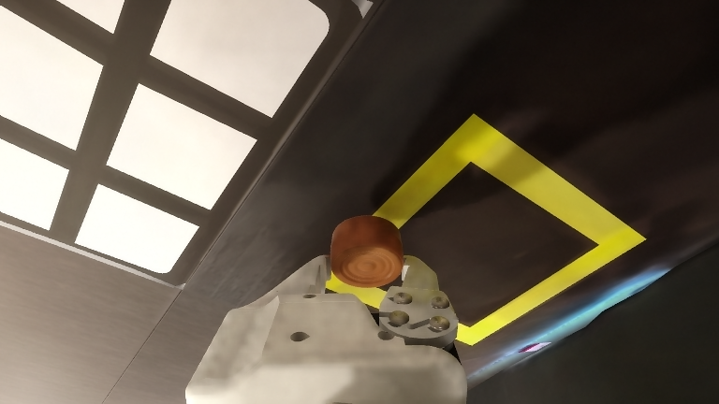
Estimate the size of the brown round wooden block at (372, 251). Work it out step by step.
Real size ≈ 3.1 cm
Edges: (330, 251), (402, 251)
Apparent size = 402 - 330 = 72 px
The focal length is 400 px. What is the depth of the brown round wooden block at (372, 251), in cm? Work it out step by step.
Distance from the camera = focal length × real size / apparent size = 400 × 3.1 / 72 = 17.2 cm
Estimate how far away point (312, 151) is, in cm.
18.1
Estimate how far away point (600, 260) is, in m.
0.23
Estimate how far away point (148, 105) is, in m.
0.17
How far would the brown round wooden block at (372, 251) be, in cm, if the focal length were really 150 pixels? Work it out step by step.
Distance from the camera = focal length × real size / apparent size = 150 × 3.1 / 72 = 6.5 cm
